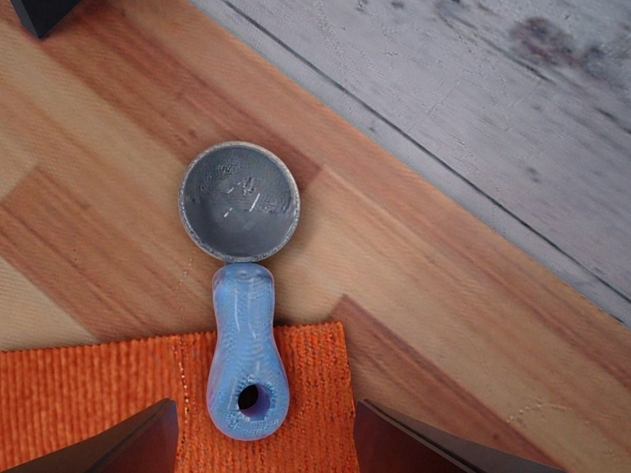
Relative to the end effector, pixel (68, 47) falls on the left.
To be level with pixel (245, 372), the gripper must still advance 0.8 inches.
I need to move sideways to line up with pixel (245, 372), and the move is 0.2 inches left.
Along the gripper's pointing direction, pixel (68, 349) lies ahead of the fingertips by 1.4 inches.
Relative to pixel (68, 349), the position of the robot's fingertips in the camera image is lower.
